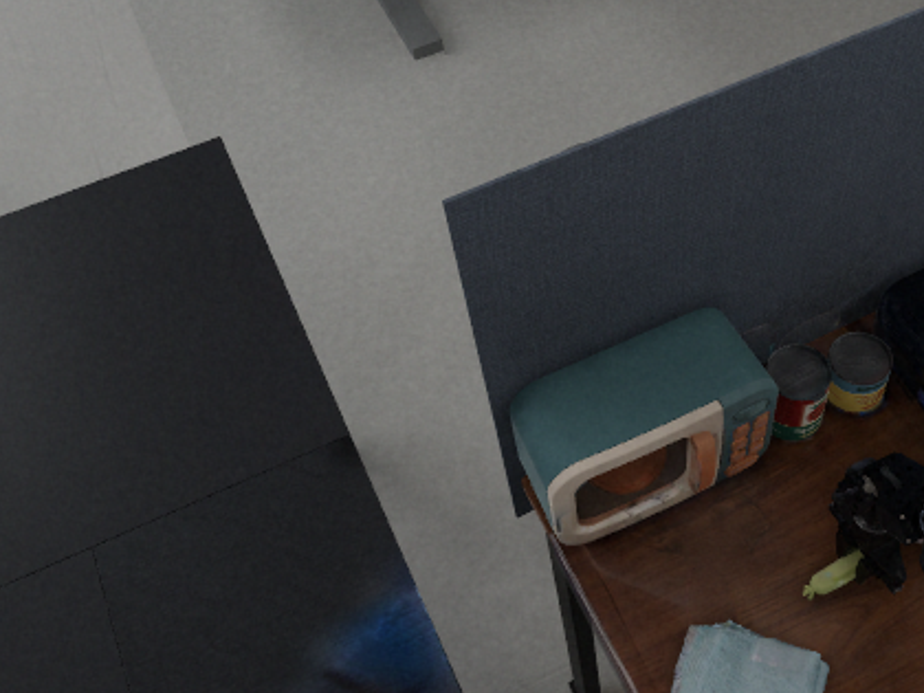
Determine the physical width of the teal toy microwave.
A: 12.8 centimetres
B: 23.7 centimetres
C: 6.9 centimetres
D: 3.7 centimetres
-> B
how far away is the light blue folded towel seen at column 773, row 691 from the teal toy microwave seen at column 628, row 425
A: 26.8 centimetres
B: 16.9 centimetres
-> A
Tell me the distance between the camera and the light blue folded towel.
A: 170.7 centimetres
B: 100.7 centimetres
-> B
